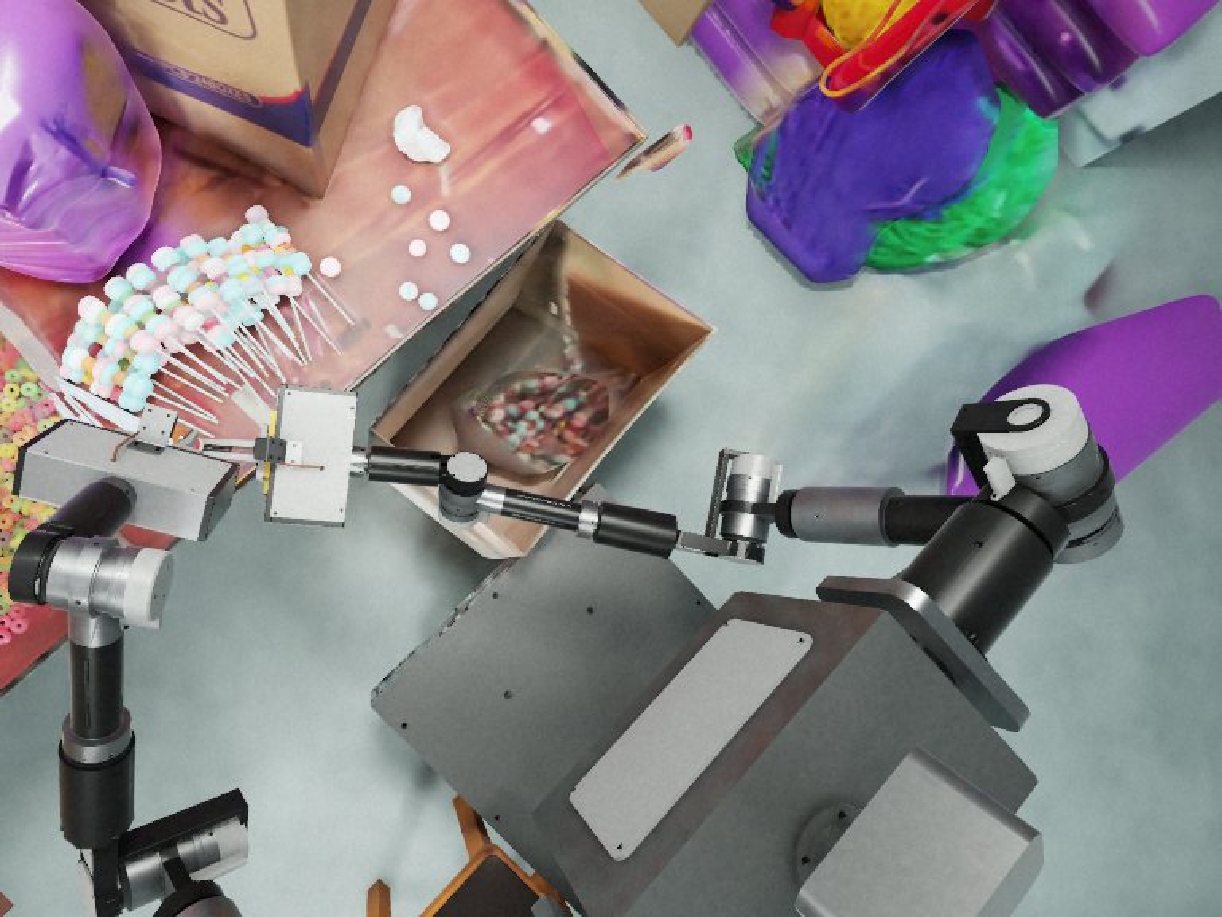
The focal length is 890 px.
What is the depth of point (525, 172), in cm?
121.0
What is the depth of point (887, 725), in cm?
63.6
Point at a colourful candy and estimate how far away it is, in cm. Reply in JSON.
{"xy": [567, 417], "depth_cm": 175.3}
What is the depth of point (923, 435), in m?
2.070
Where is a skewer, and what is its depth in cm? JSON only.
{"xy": [234, 287], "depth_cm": 101.5}
